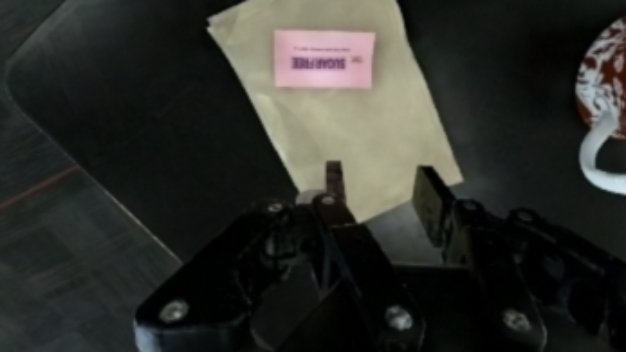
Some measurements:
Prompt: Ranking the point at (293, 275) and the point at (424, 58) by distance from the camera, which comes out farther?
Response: the point at (293, 275)

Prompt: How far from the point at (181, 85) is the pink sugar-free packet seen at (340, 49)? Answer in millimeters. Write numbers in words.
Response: one hundred six millimetres

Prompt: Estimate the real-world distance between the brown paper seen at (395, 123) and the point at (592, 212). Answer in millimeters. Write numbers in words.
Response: one hundred eighty-five millimetres

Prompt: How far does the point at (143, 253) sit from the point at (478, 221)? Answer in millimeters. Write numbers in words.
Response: one thousand six hundred nineteen millimetres

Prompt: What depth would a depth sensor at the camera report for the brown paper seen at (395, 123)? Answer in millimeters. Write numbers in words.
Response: two hundred thirty-seven millimetres

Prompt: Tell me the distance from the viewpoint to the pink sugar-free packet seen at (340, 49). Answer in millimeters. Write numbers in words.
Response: two hundred thirteen millimetres

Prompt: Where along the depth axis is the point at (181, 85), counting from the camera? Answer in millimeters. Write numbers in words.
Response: two hundred thirty-three millimetres

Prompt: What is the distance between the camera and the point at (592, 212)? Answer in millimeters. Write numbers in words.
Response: two hundred seventy-six millimetres

